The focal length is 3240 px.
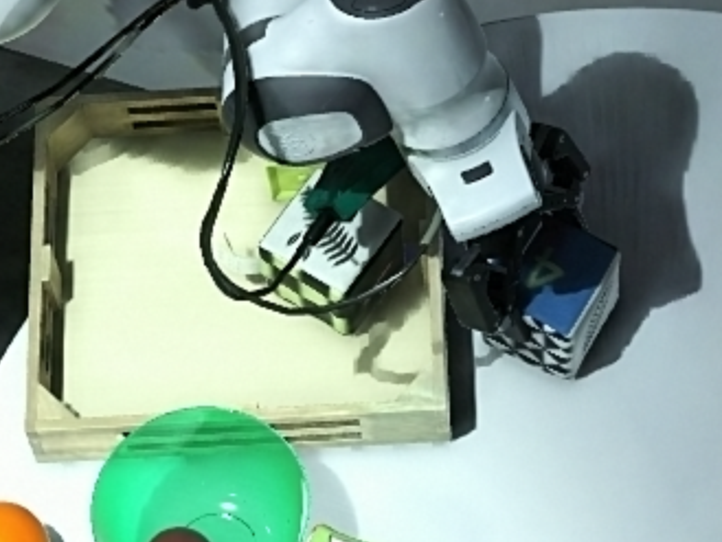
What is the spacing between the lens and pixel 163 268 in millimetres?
2413

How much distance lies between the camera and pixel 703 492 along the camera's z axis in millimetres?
2295

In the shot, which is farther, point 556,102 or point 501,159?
point 556,102

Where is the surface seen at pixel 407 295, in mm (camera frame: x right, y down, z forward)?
(34, 18, 2386)

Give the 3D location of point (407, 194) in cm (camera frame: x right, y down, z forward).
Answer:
(3.5, -5.8, 242.8)

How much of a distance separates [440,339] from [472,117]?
0.23m

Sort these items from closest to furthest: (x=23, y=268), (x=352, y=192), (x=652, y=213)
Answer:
(x=352, y=192) < (x=652, y=213) < (x=23, y=268)

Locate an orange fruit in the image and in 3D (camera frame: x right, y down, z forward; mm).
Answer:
(5, 540), at (-246, 187, 2243)

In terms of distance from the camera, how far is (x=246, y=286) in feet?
7.87

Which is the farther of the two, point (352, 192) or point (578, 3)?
point (578, 3)

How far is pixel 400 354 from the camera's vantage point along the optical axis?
2.36m

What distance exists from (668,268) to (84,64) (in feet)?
1.49

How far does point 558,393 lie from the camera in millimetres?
2342

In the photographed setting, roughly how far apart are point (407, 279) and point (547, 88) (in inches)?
7.74

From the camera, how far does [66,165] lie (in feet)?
8.08

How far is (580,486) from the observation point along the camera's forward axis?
2.31m

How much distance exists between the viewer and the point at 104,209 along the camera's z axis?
244.2cm

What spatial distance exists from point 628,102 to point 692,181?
84 mm
